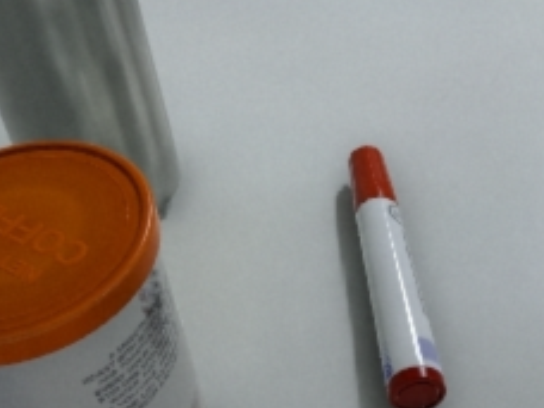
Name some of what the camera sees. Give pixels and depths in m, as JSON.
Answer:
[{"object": "orange-lidded canister", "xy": [44, 263], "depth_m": 0.258}]

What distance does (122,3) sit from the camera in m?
0.386

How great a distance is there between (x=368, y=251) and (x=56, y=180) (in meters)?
0.161

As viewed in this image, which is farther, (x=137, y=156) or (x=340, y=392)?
(x=137, y=156)

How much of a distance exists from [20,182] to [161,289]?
51 mm

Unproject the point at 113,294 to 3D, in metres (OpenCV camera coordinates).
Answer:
(-0.040, 0.023, 0.250)

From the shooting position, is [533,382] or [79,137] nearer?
[533,382]

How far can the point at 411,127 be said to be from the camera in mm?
482

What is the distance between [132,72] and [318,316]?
4.99 inches

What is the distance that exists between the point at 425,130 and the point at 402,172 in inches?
1.31

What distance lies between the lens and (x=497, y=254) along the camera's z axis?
0.416 m

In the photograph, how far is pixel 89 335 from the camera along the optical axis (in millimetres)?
253

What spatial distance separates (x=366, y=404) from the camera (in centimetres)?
37.1

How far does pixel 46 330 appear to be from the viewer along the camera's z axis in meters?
0.242

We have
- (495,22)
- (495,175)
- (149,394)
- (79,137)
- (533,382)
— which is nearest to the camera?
(149,394)

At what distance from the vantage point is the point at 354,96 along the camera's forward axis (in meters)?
0.506

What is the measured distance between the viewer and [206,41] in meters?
0.559

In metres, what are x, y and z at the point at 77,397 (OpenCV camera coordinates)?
(-0.051, 0.051, 0.264)
